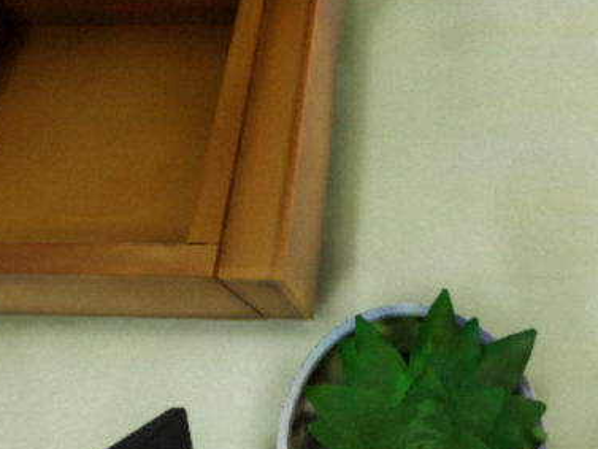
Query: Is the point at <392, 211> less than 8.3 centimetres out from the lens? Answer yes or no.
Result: no
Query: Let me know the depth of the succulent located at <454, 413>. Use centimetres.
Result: 9.2
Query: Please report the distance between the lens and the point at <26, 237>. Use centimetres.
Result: 18.2
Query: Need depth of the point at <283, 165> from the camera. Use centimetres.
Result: 12.4
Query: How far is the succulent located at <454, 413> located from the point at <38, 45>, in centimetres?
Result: 21.9
